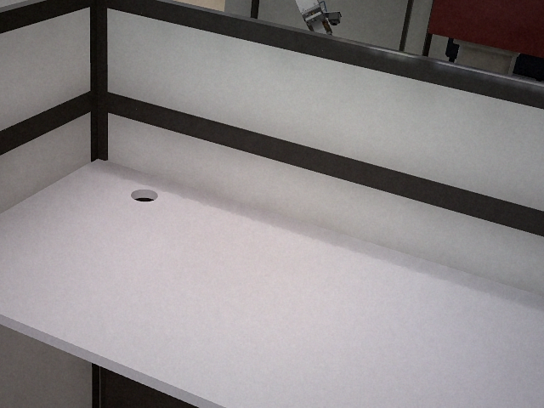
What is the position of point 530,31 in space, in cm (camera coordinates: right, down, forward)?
(55.6, -36.9, 166.9)

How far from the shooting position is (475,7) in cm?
169.8

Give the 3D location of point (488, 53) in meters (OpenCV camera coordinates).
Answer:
(0.488, -0.338, 1.750)

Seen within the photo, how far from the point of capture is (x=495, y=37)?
1705 millimetres

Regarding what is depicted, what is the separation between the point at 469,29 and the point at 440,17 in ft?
0.23

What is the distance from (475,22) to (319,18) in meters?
0.35

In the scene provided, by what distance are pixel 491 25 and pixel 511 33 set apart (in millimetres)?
46

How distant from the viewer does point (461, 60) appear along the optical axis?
178.2 centimetres

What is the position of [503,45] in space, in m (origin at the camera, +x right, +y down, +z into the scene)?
(0.508, -0.348, 1.704)

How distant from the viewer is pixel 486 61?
175.8 centimetres

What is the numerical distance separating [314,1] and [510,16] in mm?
423

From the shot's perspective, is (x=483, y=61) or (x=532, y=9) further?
(x=483, y=61)

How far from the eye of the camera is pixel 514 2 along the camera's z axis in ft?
5.45

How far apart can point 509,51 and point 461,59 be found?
11.0 centimetres

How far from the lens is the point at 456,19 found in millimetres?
1725

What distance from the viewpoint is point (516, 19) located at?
5.484 ft

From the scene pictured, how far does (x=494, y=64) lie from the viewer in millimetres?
1753

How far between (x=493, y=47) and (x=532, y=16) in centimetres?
10.3

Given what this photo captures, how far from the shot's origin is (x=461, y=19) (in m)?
1.72
